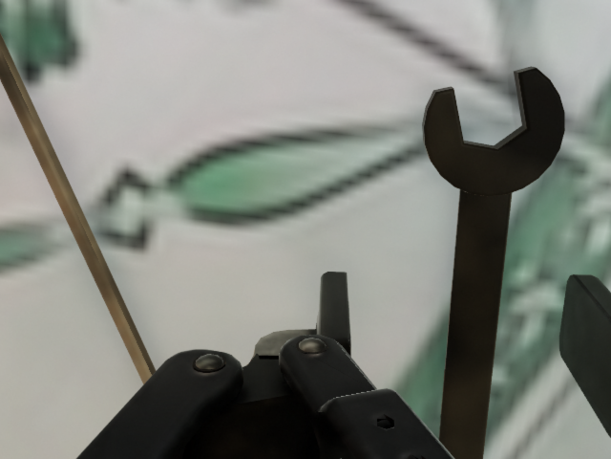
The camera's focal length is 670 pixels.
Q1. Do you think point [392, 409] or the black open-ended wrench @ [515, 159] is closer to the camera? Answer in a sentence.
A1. From the camera's viewpoint, the closer of point [392, 409] and the black open-ended wrench @ [515, 159] is point [392, 409].

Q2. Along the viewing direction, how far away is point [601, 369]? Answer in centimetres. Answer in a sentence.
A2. The estimated depth of point [601, 369] from the camera is 13.9 cm.

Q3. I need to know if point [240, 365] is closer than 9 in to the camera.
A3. yes

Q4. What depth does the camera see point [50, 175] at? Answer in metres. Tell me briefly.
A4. Point [50, 175] is at a depth of 0.174 m.

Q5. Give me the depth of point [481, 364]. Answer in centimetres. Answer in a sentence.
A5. From the viewpoint of this photo, point [481, 364] is 18.2 cm away.

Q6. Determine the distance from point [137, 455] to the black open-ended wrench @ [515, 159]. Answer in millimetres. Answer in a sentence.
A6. The direct distance between point [137, 455] and the black open-ended wrench @ [515, 159] works out to 114 mm.

